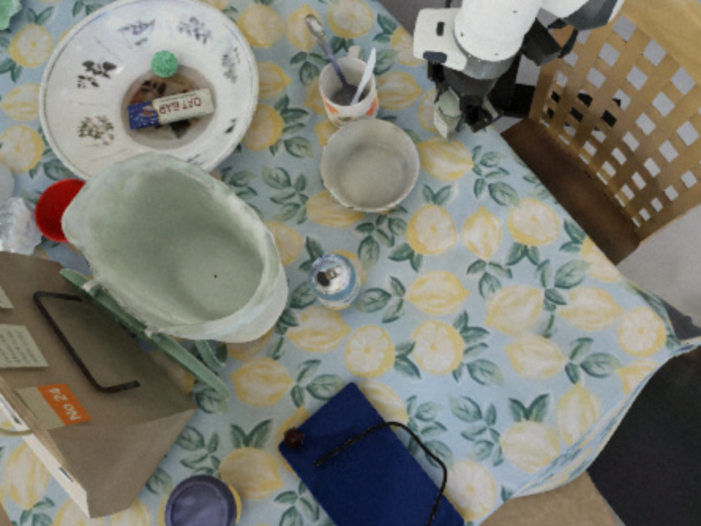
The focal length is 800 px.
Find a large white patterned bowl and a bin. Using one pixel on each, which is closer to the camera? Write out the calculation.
Large white patterned bowl: pixel (179, 26), depth ~ 128.7 cm
Bin: pixel (150, 275), depth ~ 113.0 cm
Depths: 113.0 < 128.7
Answer: bin
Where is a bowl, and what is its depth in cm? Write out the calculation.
Pixel: (374, 172)
Opposite edges: (320, 165), (419, 165)
Size in pixels = 419 - 320 = 99 px
True size ~ 14.8 cm
Depth = focal length * true size / size in pixels = 800 * 14.8 / 99 = 119.6 cm
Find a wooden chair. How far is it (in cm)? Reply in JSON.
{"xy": [673, 5], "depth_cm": 112.1}
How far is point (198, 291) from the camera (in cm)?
117.0
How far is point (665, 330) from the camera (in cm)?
116.3
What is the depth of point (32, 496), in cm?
110.5
